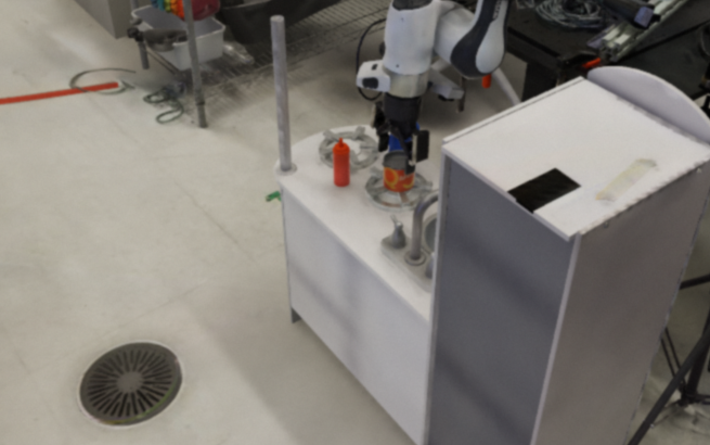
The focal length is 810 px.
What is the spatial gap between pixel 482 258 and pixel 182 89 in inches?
71.04

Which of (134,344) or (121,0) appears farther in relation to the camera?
(121,0)

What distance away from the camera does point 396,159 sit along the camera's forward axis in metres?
1.625

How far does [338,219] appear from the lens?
159.1 centimetres

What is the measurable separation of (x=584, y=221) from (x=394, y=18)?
0.559 m

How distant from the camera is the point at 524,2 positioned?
1701 millimetres

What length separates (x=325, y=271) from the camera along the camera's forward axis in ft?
5.541

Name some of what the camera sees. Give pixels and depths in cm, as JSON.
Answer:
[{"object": "grey faucet spout", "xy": [415, 245], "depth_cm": 145.0}]

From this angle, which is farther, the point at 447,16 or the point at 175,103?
the point at 175,103

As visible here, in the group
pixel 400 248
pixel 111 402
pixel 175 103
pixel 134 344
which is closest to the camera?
pixel 400 248

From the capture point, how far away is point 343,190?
166.1cm

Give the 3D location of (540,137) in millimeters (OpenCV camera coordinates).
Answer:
(264, -121, 1143)

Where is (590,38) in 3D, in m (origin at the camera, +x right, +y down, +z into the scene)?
(0.474, -0.370, 1.606)

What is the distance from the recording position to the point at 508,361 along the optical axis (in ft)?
4.113

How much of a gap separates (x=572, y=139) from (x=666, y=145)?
0.129 meters

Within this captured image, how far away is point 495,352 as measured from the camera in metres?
1.273

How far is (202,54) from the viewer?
2.630 metres

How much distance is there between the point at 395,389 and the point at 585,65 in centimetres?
73.4
